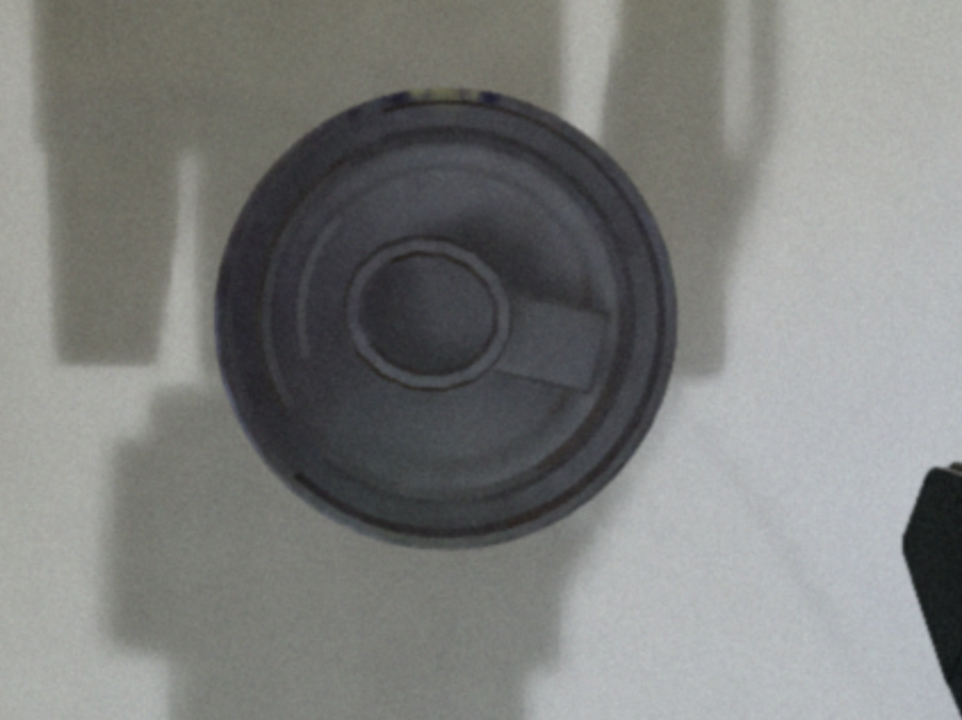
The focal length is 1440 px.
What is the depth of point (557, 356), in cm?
16.8
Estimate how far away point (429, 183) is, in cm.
17.0
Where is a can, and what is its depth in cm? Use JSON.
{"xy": [393, 260], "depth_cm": 16.8}
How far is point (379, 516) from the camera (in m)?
0.169
